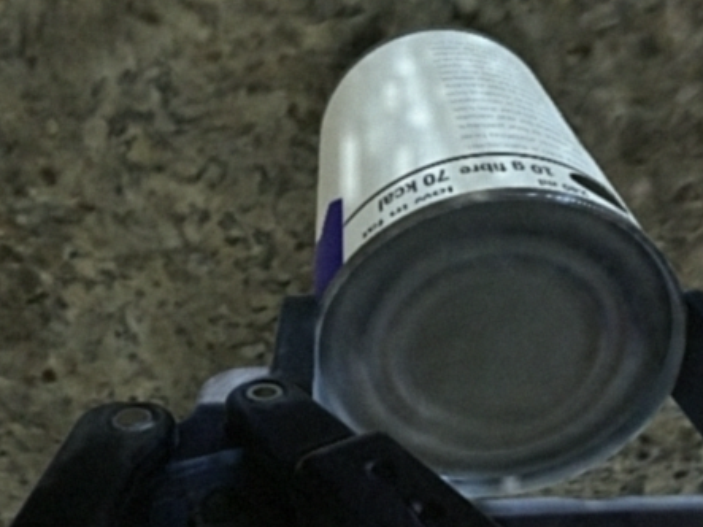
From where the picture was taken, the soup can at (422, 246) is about 14.4 centimetres away.
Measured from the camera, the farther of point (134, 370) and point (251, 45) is point (134, 370).
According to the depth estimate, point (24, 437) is 34.5 centimetres from the camera.
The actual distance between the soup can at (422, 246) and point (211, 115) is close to 14.5 centimetres.
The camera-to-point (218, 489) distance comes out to 11.2 centimetres.
